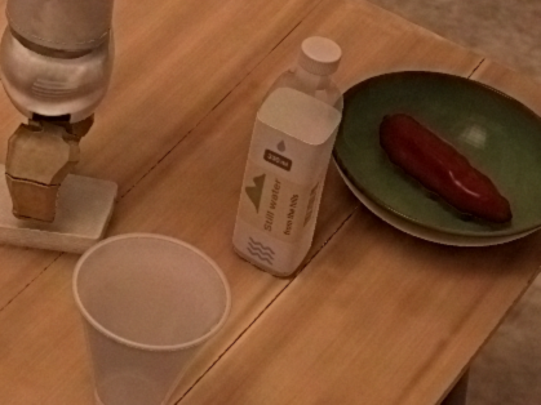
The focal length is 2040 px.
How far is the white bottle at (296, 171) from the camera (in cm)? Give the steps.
Physical size ≈ 6.4 cm
Edge pixels: (247, 159), (325, 178)
Size in the image = sqrt((325 - 247)^2 + (178 - 159)^2) = 80 px
Depth = focal length * physical size / size in the image = 2040 * 6.4 / 80 = 163.2 cm
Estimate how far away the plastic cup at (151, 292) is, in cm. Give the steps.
Physical size ≈ 11.6 cm
Edge pixels: (139, 232), (172, 392)
Size in the image = sqrt((172 - 139)^2 + (392 - 232)^2) = 163 px
Depth = focal length * physical size / size in the image = 2040 * 11.6 / 163 = 145.2 cm
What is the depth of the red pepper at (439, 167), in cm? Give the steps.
Physical size ≈ 13.6 cm
Edge pixels: (381, 122), (508, 220)
Size in the image = sqrt((508 - 381)^2 + (220 - 122)^2) = 160 px
Depth = focal length * physical size / size in the image = 2040 * 13.6 / 160 = 173.4 cm
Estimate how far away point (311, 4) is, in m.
1.907
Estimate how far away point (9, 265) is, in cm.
159.6
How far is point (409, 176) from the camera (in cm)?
169.6
